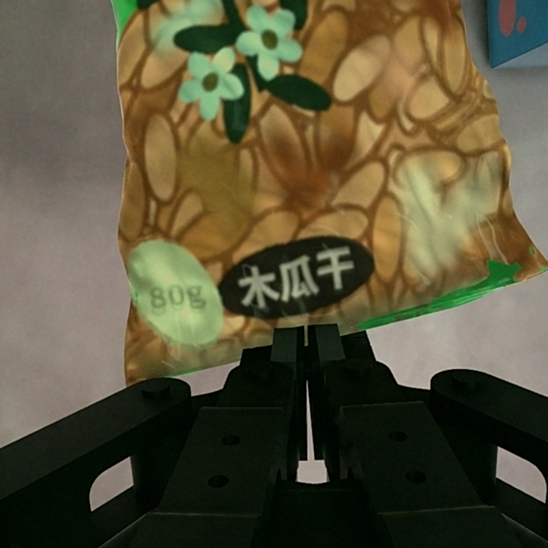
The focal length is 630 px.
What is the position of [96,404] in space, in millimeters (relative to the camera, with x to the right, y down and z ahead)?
(-30, 22, 106)

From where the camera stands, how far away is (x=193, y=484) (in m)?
0.075

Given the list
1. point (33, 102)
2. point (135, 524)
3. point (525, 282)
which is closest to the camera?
point (135, 524)

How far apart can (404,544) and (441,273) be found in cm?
9.0

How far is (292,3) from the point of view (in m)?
0.117

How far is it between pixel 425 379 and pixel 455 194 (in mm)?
143

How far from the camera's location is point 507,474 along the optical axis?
27.6cm

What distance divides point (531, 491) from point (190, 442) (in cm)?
24.3

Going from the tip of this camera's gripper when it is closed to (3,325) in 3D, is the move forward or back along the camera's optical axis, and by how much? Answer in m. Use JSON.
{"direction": "forward", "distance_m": 0.090}

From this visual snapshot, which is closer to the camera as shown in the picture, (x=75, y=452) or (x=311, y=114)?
(x=75, y=452)

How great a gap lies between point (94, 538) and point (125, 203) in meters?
0.065

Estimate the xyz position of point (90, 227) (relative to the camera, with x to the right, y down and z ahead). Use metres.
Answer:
(-0.071, -0.018, 0.243)

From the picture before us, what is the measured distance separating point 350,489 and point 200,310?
0.200 ft

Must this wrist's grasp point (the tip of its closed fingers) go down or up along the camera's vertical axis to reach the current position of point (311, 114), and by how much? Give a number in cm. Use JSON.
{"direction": "up", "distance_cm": 4.9}

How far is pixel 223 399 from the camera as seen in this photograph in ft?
0.347

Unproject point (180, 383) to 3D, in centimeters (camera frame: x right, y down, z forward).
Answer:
(-1.7, 2.0, 11.2)

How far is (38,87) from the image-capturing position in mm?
234

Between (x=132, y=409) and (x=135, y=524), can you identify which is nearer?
(x=135, y=524)

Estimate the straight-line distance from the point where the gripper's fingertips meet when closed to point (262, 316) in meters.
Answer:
0.021

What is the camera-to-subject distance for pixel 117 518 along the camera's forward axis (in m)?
0.108

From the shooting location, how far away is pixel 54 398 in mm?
248

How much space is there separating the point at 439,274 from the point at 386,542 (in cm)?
8.8

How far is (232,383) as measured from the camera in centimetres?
11.1

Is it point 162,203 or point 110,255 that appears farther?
point 110,255

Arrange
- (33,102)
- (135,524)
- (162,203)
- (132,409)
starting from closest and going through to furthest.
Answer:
1. (135,524)
2. (132,409)
3. (162,203)
4. (33,102)

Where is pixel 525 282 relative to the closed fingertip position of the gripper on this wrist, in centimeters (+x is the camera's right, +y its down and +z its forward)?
(9.9, -1.5, 11.4)

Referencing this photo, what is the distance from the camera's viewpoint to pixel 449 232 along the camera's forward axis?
141mm
